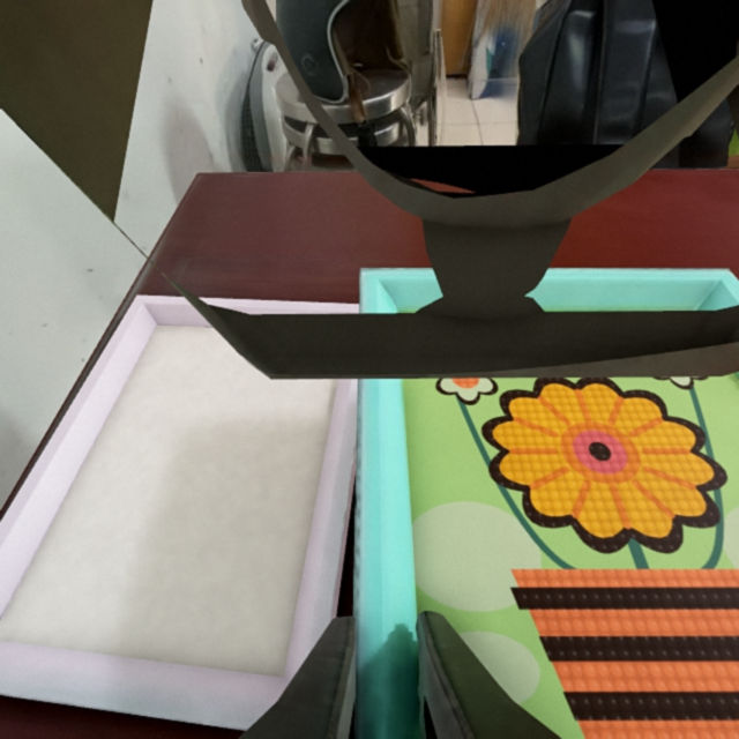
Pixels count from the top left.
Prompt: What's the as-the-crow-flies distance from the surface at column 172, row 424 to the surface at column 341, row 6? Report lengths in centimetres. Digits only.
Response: 88.2

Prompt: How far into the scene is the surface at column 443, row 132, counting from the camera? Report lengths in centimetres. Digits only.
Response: 144.4

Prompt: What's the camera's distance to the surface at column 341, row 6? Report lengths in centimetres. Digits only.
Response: 78.5

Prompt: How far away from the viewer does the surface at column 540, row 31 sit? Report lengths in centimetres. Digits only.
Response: 57.2

